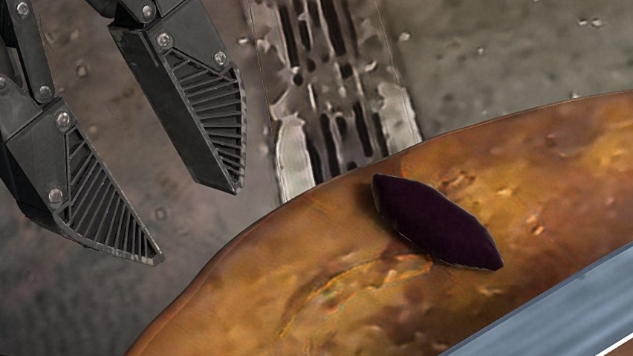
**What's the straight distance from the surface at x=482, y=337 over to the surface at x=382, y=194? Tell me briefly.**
That's roughly 12.7 cm.

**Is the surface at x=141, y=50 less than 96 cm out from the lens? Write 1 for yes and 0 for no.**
1

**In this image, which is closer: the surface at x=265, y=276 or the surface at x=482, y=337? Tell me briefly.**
Pretty sure it's the surface at x=482, y=337.

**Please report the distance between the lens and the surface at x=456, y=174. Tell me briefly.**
Somewhere near 56.9 cm.

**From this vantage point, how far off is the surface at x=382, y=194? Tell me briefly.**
It's 54.9 cm away.

